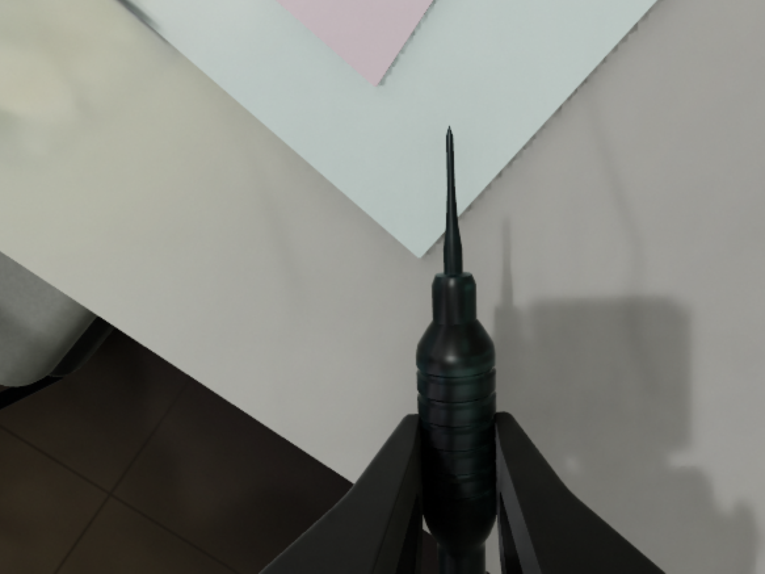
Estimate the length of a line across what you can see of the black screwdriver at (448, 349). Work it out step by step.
Real span: about 1.5 cm
Edge pixels: (416, 350), (494, 348)
Span in pixels = sqrt((494 - 416)^2 + (350 - 348)^2) = 78 px
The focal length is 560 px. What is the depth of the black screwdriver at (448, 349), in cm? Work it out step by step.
Depth = focal length * real span / span in pixels = 560 * 1.5 / 78 = 10.8 cm
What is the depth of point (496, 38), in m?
0.15
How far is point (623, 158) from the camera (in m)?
0.16
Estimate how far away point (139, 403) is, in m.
0.92
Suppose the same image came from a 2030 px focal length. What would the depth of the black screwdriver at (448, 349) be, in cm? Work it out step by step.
Depth = focal length * real span / span in pixels = 2030 * 1.5 / 78 = 39.0 cm
